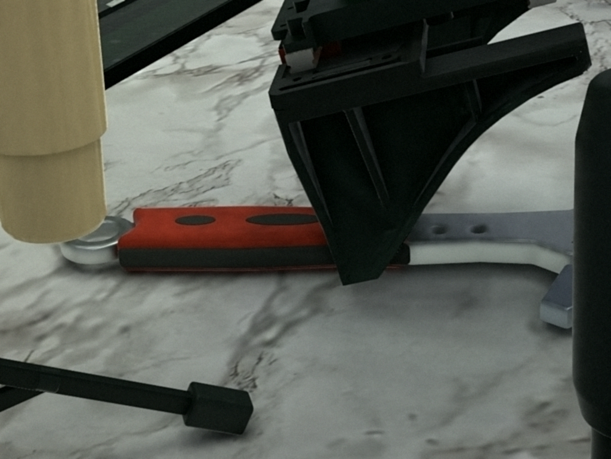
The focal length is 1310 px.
[request] Tell me the distance from the viewpoint to point (57,140). Give it in centimeters.
[reply] 29.0 cm
[request] How far back from the lens is the red adjustable wrench at (192,237) (centimeters)?
[reply] 48.7 cm
[request] quick check: the black tripod stand at (37,380) or point (189,266) closer to cam?
[reply] The black tripod stand at (37,380)
[request] Estimate how far from the lens point (116,388) is. Give it in centimeters.
[reply] 37.9 cm
[request] Say the depth of point (580,42). Give it in centimeters.
[reply] 39.7 cm
[request] Nearer to camera: point (37,112), or point (147,6)?
[reply] Point (37,112)
[request] Would you say point (533,245) sits under 20 cm away from the camera? Write 1 for yes and 0 for no.
[reply] 0
